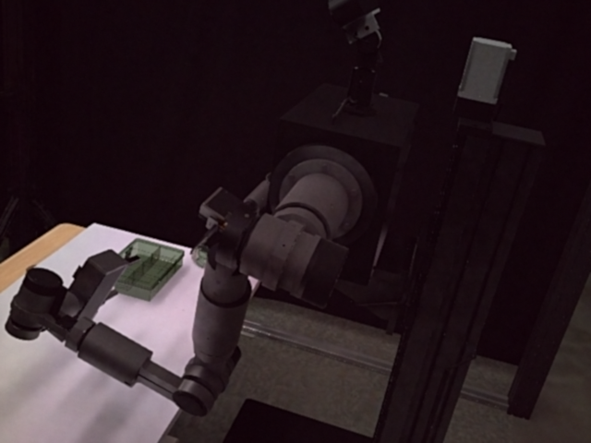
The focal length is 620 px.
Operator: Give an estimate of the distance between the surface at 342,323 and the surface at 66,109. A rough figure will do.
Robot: 1.4 meters.
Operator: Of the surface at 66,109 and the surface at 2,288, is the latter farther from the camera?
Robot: No.
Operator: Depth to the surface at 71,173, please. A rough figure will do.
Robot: 2.6 meters.
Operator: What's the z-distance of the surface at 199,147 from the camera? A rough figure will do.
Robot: 2.4 meters.
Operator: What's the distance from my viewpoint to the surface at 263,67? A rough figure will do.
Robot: 2.2 meters.
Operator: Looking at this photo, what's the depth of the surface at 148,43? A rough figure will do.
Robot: 2.3 meters.
